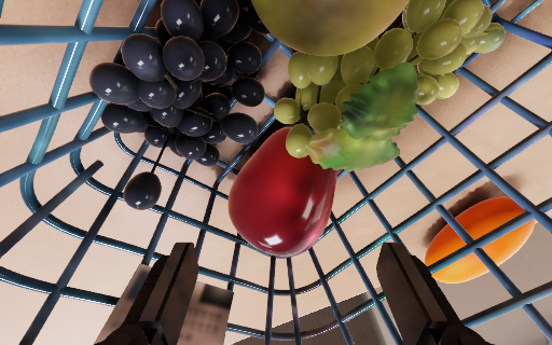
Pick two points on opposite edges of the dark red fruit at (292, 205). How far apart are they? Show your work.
Actual size: about 6.7 cm
Edge pixels: (246, 162), (322, 234)
Size in pixels = sqrt((322 - 246)^2 + (234 - 162)^2) = 105 px
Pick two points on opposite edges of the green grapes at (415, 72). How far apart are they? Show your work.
Actual size: about 13.1 cm
Edge pixels: (289, 130), (505, 32)
Size in pixels = sqrt((505 - 289)^2 + (130 - 32)^2) = 237 px
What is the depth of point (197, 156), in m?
0.150
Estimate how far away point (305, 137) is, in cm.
13.9
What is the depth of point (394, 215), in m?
0.258
